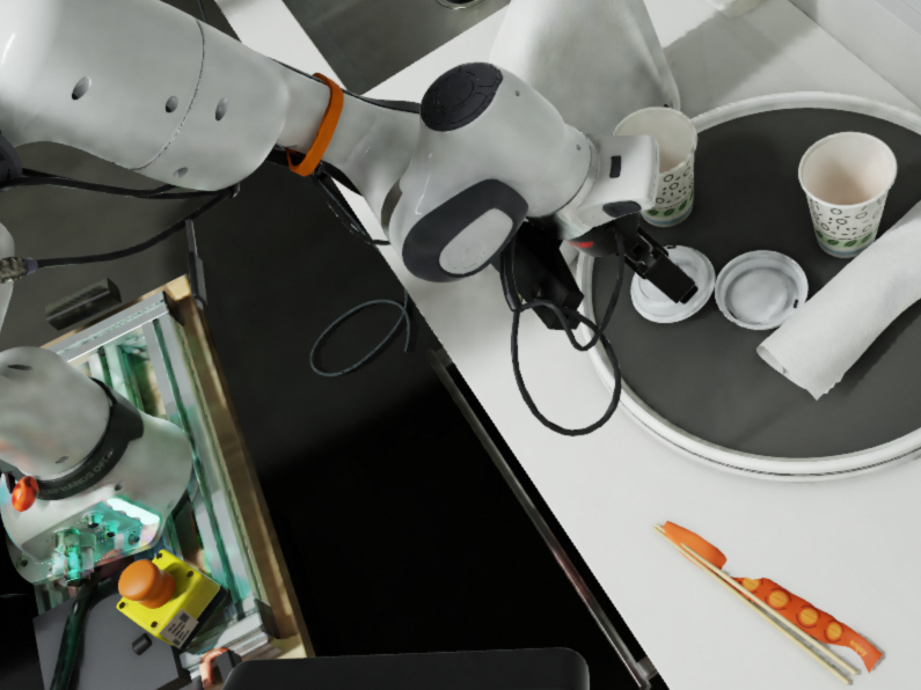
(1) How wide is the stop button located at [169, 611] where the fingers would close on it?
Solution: About 10 centimetres
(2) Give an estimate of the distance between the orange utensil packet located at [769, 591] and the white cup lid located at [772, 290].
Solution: About 30 centimetres
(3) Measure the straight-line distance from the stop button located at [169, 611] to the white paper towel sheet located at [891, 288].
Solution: About 78 centimetres
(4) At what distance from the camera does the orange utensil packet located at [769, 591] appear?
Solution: About 94 centimetres
